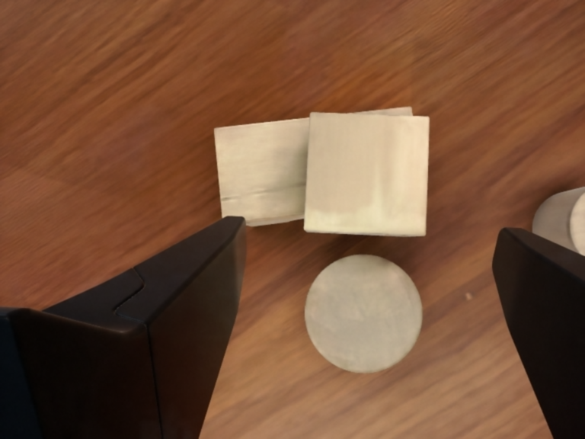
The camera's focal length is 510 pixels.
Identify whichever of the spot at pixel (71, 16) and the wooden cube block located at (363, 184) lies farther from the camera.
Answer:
The spot at pixel (71, 16).
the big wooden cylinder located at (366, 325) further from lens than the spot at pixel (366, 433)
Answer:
No.
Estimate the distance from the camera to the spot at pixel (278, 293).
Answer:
19.6 centimeters.
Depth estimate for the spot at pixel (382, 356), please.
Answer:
13.4 centimeters.
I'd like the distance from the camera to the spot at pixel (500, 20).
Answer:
19.7 centimeters.
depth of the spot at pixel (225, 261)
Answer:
9.2 centimeters.
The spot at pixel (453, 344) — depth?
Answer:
19.2 centimeters.
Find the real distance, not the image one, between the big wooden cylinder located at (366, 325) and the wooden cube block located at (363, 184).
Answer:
3.8 centimeters.
